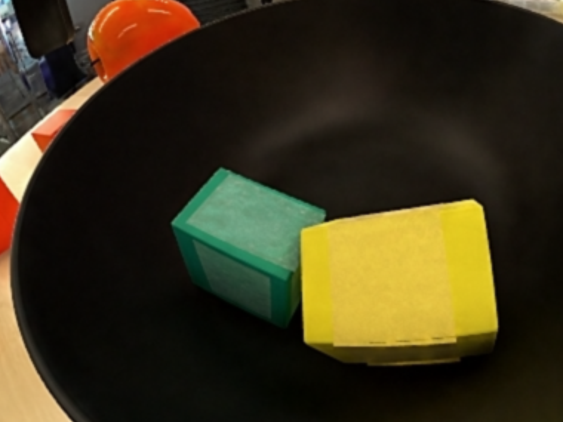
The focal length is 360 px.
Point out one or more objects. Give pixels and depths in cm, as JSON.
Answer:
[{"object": "yellow block", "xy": [384, 285], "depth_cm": 6.8}, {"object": "green block", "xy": [236, 240], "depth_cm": 8.7}]

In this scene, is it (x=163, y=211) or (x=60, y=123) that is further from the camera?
(x=60, y=123)

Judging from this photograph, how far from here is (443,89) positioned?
0.135m

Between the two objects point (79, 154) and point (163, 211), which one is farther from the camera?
point (163, 211)

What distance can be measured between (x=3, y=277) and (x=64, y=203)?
12.3 cm

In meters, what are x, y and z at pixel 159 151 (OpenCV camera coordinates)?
(-0.048, -0.021, 0.133)

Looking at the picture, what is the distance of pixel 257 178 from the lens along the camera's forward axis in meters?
0.153

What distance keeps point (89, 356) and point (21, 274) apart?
0.020 metres

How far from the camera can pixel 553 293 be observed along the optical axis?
0.239 ft

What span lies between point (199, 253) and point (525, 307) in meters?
0.089

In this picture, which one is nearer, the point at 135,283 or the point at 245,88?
the point at 135,283

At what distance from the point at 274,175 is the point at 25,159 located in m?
0.232

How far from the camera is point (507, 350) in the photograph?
0.071 meters

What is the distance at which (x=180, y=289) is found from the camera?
112 millimetres

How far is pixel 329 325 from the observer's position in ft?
0.235

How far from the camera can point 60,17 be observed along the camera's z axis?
101 mm

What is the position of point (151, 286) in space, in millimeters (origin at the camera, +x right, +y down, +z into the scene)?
(-40, 23, 104)

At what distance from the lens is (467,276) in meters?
0.060
